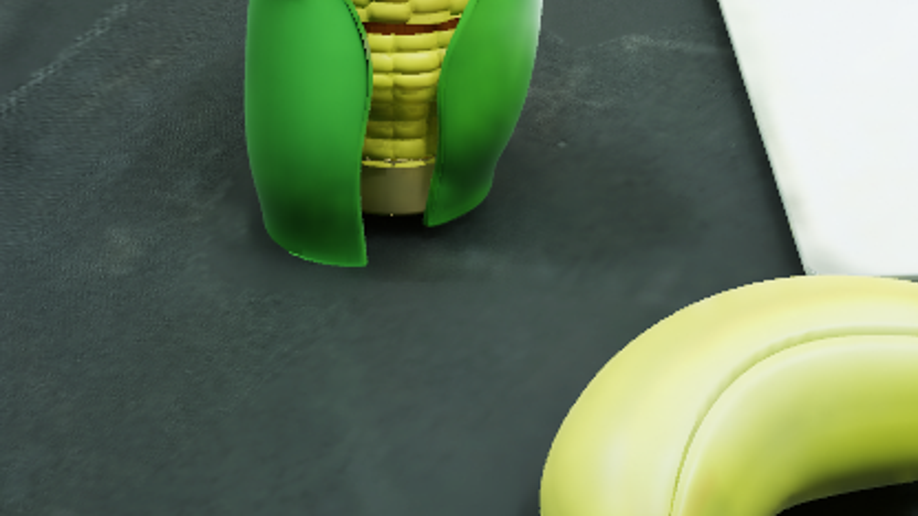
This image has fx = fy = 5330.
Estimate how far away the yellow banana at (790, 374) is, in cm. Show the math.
Actual size ≈ 3.4 cm
Edges: (767, 280), (820, 497)
Size in pixels = √((820 − 767)² + (497 − 280)²) = 223 px
Distance = focal length × actual size / size in pixels = 5330 × 3.4 / 223 = 81.3 cm
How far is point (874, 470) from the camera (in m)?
0.817
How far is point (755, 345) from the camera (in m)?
0.808
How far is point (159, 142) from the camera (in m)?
0.912
